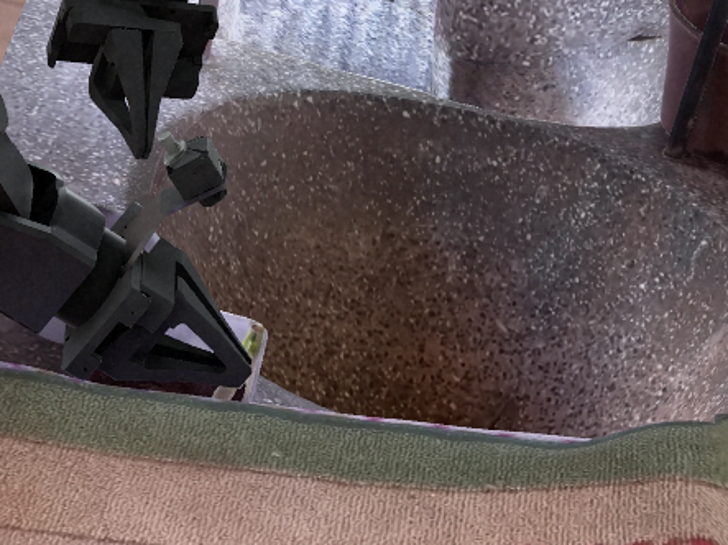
[request] Give me the depth of pixel (x=474, y=153). Use m.
[reply] 1.95 m
[request] Length of the straight line joining pixel (x=557, y=15) and pixel (x=237, y=283) in m?
[reply] 0.65 m
[request] Depth reading at pixel (x=367, y=251) in m?
[reply] 1.94 m
[request] Is pixel (x=237, y=283) nearer to the camera than pixel (x=526, y=18), or the other way round?
[reply] pixel (x=237, y=283)
[request] Is pixel (x=557, y=15) more than 1 m from where the picture was taken? Reply YES or NO.
[reply] YES
[request] How far into the scene is pixel (x=153, y=508), counting from the camera in m?
[reply] 1.17 m
[request] Measure the straight-line distance from pixel (x=677, y=117) to pixel (x=474, y=153). Use m.
[reply] 0.17 m
